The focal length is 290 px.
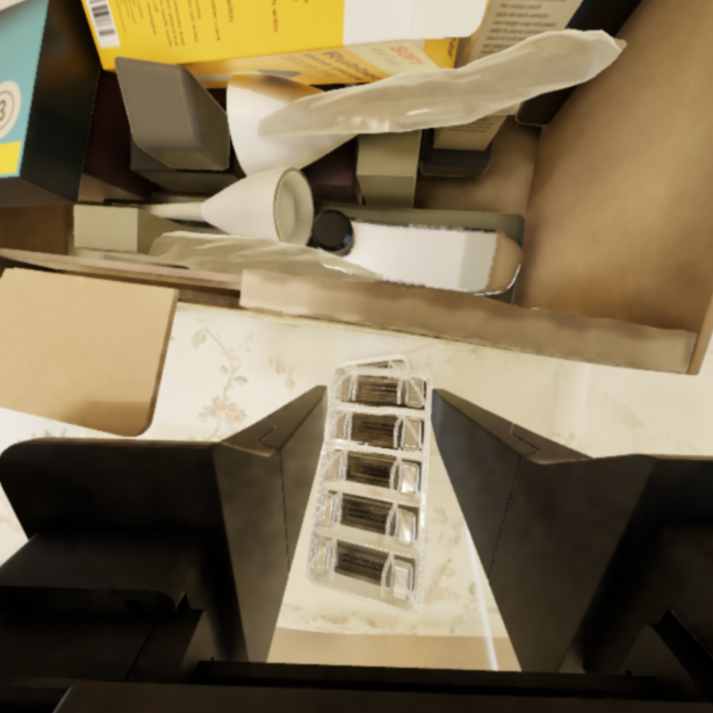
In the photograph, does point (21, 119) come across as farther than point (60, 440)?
Yes

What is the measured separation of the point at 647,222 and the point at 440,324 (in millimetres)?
63

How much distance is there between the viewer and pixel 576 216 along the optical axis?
4.08 inches

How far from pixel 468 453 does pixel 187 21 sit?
15.2 centimetres

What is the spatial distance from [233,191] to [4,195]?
0.093m

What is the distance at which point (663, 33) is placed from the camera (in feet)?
0.252

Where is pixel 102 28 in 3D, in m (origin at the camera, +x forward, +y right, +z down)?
(0.100, -0.091, -0.118)

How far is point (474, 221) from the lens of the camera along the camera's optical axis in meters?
0.135

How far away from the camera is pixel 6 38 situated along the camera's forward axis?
0.101 metres

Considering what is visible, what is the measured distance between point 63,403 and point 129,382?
0.67 inches

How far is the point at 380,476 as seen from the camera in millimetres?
105

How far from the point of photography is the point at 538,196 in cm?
13.6

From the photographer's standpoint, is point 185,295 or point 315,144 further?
point 315,144

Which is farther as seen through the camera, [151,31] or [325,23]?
[151,31]

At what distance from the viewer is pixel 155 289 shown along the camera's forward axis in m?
0.072

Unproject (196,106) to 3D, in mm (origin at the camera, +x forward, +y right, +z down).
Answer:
(96, -55, -86)

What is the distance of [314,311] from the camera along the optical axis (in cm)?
6.5
